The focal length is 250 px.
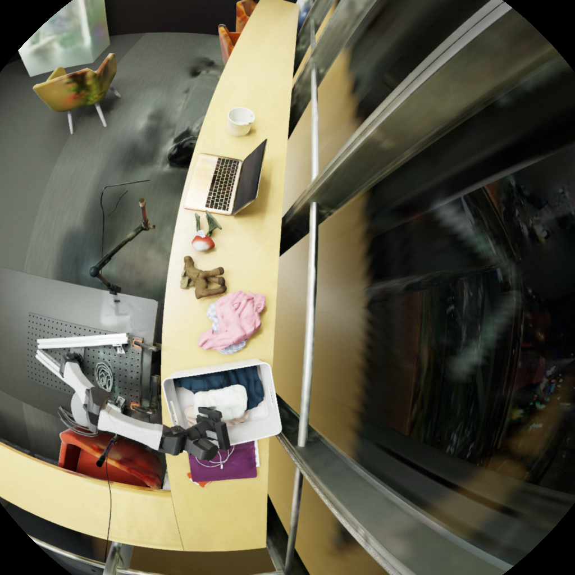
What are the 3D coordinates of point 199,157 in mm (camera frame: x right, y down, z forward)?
(-407, -602, 988)

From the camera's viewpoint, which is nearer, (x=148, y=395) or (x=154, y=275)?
(x=148, y=395)

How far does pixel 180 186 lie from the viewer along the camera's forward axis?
167.9 cm

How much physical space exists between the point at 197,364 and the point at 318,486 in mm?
629

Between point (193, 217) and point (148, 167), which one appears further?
point (148, 167)

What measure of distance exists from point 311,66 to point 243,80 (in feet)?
1.429

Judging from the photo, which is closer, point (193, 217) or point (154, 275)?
point (193, 217)

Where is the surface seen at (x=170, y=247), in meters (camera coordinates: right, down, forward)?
(-0.830, -0.286, 1.614)

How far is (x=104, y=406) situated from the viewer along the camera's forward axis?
485mm

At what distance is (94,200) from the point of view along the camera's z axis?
4.710ft

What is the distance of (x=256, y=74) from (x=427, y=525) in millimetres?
2164

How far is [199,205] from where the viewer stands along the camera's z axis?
967 millimetres

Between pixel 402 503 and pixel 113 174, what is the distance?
2.500m

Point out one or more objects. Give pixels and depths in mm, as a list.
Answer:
- pink cloth (240, 315): 891 mm
- laptop (209, 188): 988 mm
- brown plush toy (198, 275): 878 mm
- red plush vegetable (199, 240): 890 mm
- white bowl (233, 115): 1025 mm

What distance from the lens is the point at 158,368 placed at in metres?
1.456

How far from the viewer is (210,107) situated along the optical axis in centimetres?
104.4

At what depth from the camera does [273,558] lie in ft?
2.651

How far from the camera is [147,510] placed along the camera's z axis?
2.296ft
